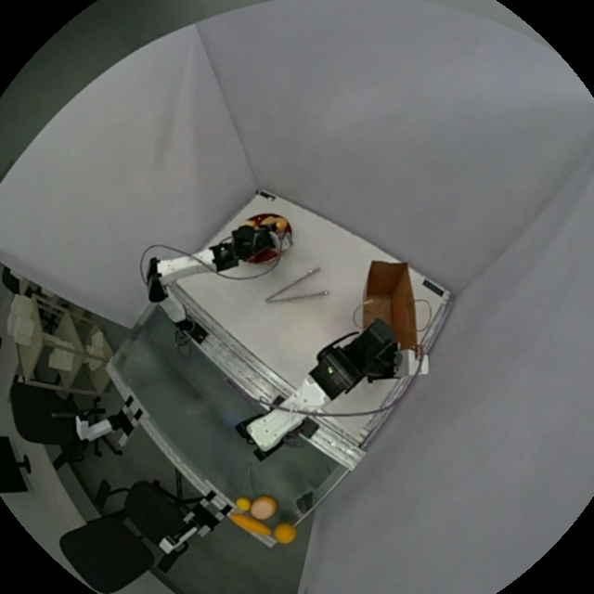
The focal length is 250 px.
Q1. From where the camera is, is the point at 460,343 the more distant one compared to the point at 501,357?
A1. yes

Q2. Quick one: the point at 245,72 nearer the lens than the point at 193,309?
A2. yes

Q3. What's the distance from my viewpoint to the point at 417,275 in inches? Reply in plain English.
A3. Along the camera's viewing axis, the point at 417,275 is 39.4 inches out.

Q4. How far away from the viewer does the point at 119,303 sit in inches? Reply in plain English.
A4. The distance between the camera and the point at 119,303 comes out to 38.6 inches.

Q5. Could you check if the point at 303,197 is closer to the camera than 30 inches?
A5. no

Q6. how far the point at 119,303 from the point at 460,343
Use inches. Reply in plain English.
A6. In the real scene, the point at 119,303 and the point at 460,343 are separated by 55.4 inches, point to point.

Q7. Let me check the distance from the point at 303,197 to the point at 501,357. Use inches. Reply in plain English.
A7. distance from the point at 303,197 to the point at 501,357 is roughly 43.4 inches

